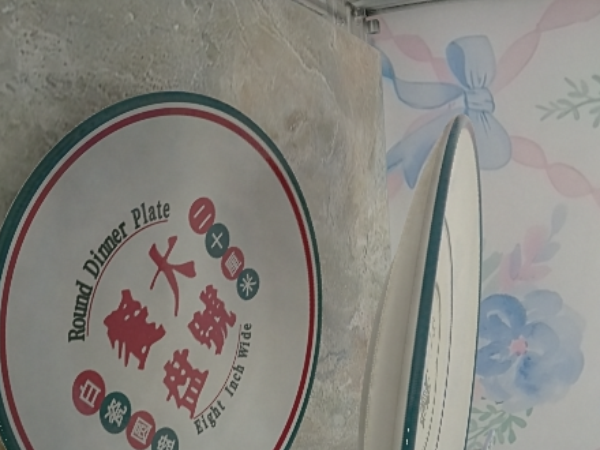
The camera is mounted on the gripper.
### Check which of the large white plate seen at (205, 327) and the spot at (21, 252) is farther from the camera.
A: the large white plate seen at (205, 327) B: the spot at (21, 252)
A

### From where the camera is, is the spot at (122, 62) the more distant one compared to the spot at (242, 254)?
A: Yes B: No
B

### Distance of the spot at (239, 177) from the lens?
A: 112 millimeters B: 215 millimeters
B

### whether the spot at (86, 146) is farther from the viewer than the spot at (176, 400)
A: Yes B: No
B

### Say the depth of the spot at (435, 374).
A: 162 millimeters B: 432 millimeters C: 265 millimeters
A

